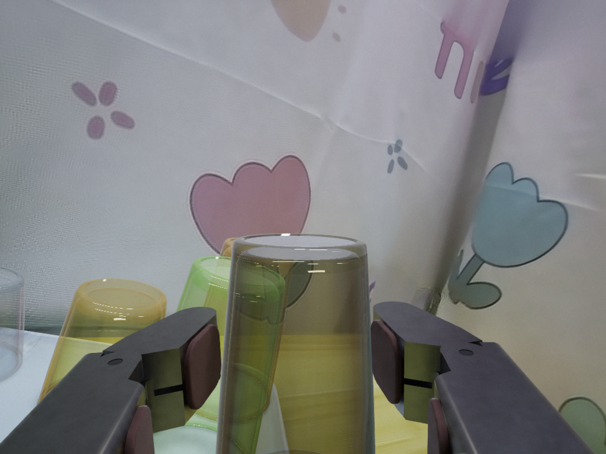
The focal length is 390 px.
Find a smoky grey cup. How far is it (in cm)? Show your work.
Location: (321, 340)
Edge pixels: (223, 343), (371, 343)
Size in pixels = 371 − 223 = 148 px
True size ≈ 6.6 cm
Depth = focal length × true size / size in pixels = 390 × 6.6 / 148 = 17.4 cm
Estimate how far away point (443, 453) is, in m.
0.101
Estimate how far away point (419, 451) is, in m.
0.355
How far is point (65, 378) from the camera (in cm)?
12.9
